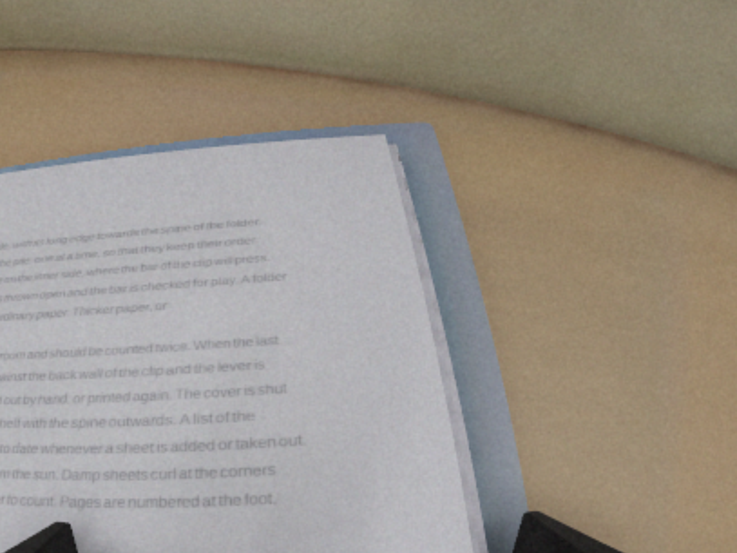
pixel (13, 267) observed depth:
14.7 centimetres
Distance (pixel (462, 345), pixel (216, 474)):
7.0 centimetres
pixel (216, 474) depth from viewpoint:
11.8 centimetres
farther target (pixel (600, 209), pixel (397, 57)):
Pixel (397, 57)
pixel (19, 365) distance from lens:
12.9 centimetres
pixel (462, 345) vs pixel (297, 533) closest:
Pixel (297, 533)
